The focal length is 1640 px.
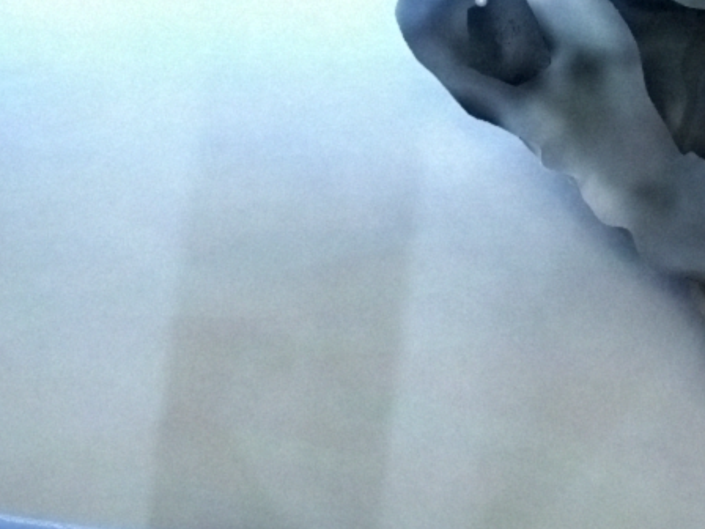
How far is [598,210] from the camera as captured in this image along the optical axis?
1.580ft

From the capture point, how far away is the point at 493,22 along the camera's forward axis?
476 millimetres

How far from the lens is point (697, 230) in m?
0.47

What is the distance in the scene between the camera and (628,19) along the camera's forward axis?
50.3 cm

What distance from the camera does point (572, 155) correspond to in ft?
1.56

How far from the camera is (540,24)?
471 millimetres
